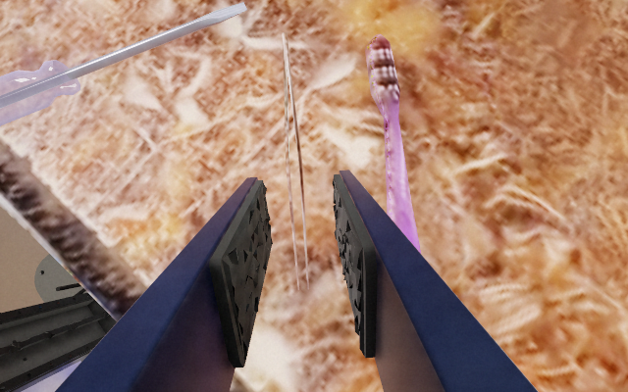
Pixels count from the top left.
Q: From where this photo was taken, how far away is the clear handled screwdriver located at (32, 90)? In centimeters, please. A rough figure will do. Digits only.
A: 12
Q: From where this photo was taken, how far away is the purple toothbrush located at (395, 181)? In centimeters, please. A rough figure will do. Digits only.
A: 11
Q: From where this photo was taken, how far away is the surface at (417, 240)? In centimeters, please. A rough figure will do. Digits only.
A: 11
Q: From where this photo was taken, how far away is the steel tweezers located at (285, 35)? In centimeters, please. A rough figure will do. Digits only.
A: 13
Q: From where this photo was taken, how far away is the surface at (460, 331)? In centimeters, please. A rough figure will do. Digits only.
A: 3
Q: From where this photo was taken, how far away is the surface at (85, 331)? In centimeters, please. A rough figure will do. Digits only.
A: 65
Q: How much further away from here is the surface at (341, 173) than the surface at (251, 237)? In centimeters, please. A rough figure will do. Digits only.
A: 2
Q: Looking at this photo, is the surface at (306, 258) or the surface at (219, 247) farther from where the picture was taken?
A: surface at (306, 258)
